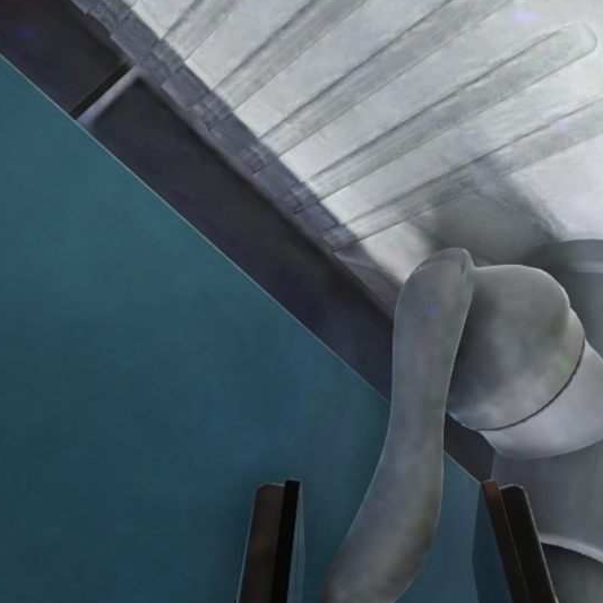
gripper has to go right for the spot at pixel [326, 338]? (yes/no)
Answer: No
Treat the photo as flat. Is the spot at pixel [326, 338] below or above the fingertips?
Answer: The spot at pixel [326, 338] appears above the fingertips in the photo.
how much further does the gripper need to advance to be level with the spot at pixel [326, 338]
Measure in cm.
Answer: I'd say 8 cm.
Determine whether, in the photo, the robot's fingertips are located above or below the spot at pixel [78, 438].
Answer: The robot's fingertips appear below the spot at pixel [78, 438] in the photo.
